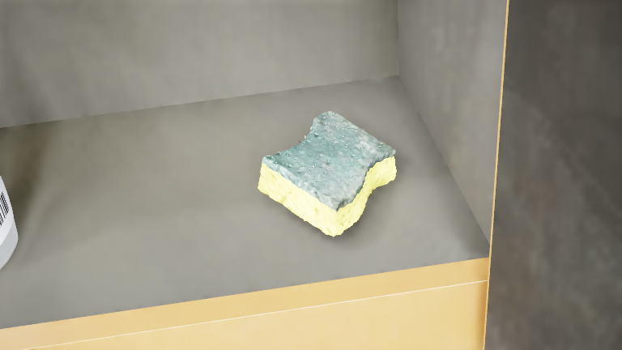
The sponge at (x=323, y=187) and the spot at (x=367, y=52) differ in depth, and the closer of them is the sponge at (x=323, y=187).
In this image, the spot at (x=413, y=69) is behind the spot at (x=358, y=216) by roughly 12.9 centimetres.
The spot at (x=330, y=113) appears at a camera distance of 49.5 centimetres.
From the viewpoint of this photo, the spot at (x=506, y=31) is 29.4 centimetres away.
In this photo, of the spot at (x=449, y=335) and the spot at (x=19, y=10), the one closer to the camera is the spot at (x=449, y=335).
